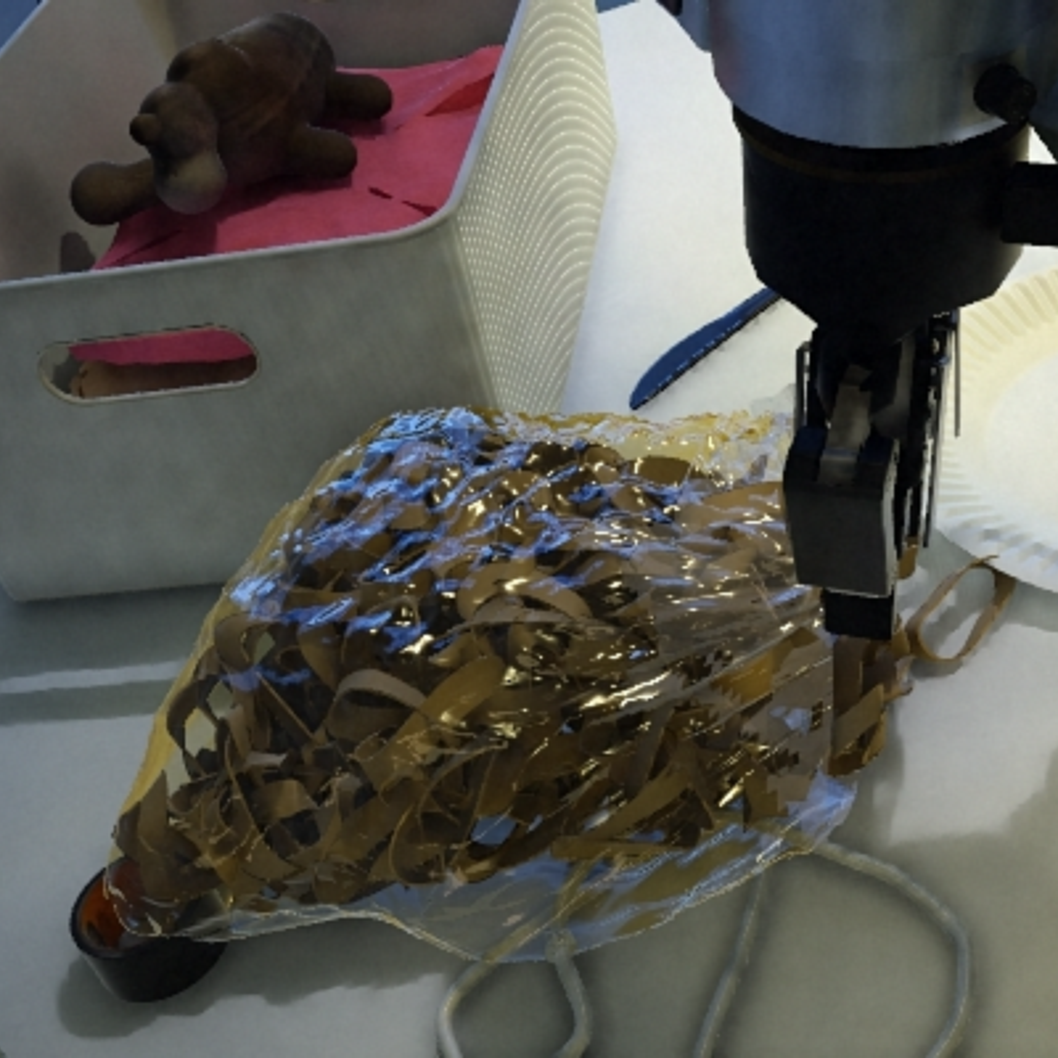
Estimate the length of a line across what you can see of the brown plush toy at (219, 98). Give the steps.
True size ≈ 6.8 cm
Edge pixels: (205, 39), (240, 185)
Apparent size = √((240 - 205)² + (185 - 39)²) = 150 px
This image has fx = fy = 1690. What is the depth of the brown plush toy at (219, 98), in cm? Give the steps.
Distance = focal length × true size / apparent size = 1690 × 6.8 / 150 = 76.6 cm
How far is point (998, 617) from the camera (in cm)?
61.9
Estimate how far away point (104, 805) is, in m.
0.631
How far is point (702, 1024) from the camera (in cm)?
51.1
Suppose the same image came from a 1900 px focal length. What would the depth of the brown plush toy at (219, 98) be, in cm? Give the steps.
Distance = focal length × true size / apparent size = 1900 × 6.8 / 150 = 86.1 cm
